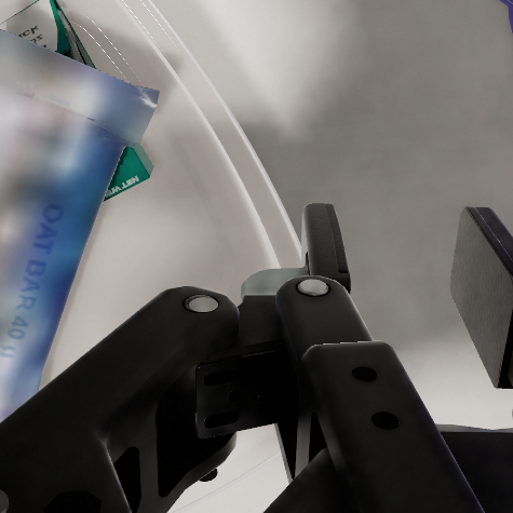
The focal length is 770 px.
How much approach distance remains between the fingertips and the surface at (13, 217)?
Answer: around 3.3 centimeters
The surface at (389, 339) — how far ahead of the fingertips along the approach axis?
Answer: around 6.5 centimeters
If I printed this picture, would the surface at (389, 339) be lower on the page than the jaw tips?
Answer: yes
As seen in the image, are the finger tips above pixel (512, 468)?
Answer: yes
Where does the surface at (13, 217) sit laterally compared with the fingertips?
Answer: left 9.5 centimeters
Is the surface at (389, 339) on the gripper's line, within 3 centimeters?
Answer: no
